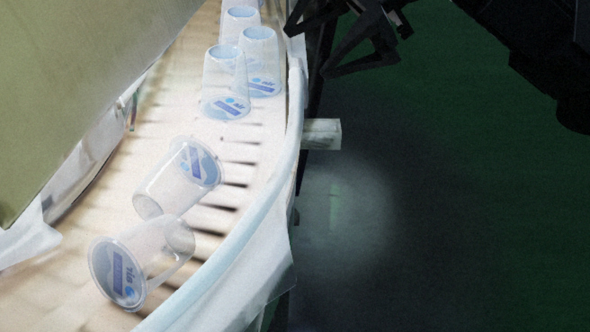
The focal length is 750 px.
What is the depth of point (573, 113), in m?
0.926
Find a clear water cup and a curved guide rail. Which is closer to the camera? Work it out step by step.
Clear water cup: at (165, 191), depth: about 75.2 cm
Curved guide rail: at (220, 255), depth: about 65.9 cm
Depths: 65.9 < 75.2
Answer: curved guide rail
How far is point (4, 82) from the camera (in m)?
0.559
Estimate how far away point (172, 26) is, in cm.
81.6
